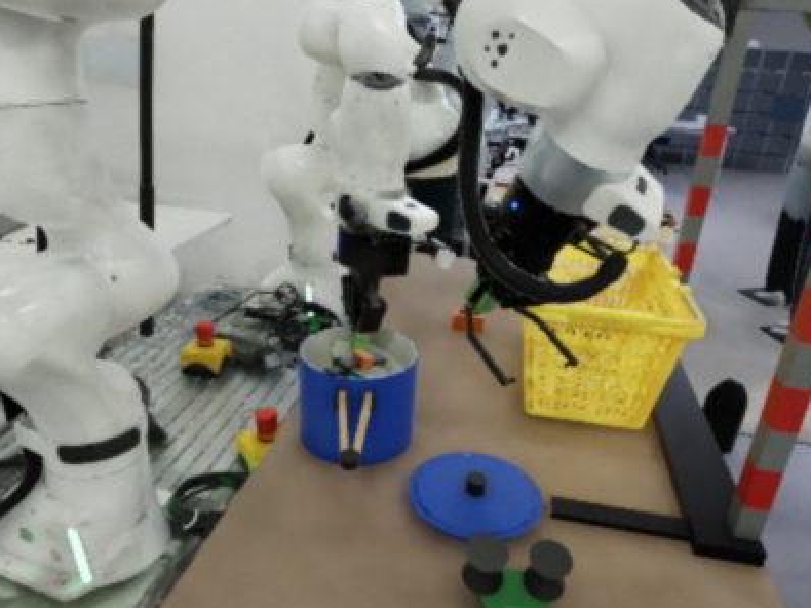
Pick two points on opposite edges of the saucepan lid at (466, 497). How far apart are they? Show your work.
Real span: about 16.1 cm
Edge pixels: (408, 497), (542, 497)
Span in the image = 542 - 408 = 134 px
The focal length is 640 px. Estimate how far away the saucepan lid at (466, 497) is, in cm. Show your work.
Distance from the camera = focal length * real span / span in the image = 640 * 16.1 / 134 = 76.9 cm
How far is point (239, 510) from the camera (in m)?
0.731
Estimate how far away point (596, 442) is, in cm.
90.4
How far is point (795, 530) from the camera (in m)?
2.080
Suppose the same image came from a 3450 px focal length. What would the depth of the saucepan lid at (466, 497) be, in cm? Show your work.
Distance from the camera = focal length * real span / span in the image = 3450 * 16.1 / 134 = 414.5 cm
